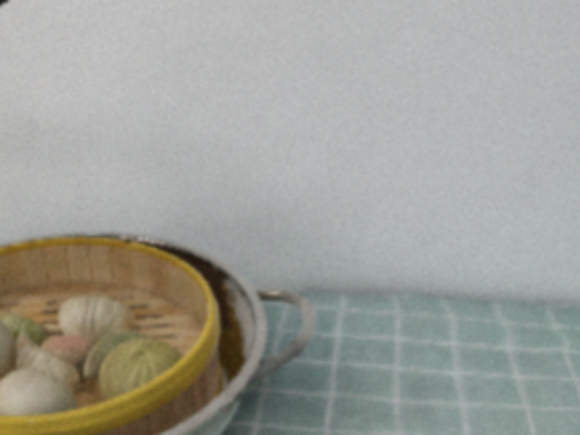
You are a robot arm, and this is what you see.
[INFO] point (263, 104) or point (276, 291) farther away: point (263, 104)
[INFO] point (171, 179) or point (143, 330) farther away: point (171, 179)
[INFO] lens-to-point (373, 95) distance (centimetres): 54.0
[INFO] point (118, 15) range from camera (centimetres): 52.8
